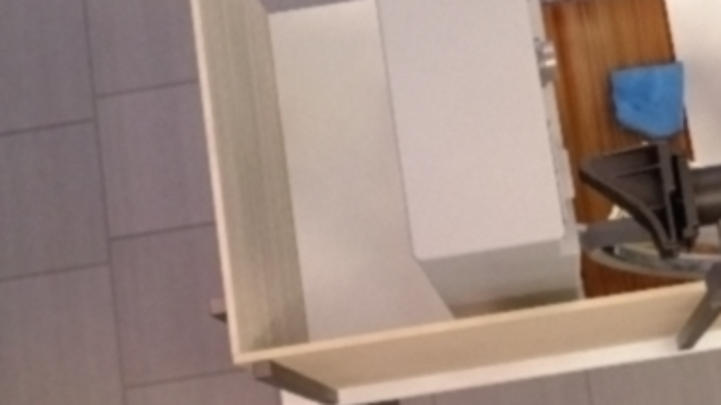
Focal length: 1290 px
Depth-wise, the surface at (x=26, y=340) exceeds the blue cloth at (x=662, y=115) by 1.00 meters.
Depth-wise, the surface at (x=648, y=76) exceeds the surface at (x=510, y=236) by 0.50 meters.
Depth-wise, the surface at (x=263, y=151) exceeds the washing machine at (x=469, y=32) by 0.50 meters.
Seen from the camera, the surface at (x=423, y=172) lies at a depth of 1.22 meters.
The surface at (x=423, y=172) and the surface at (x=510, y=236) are 0.10 meters apart.
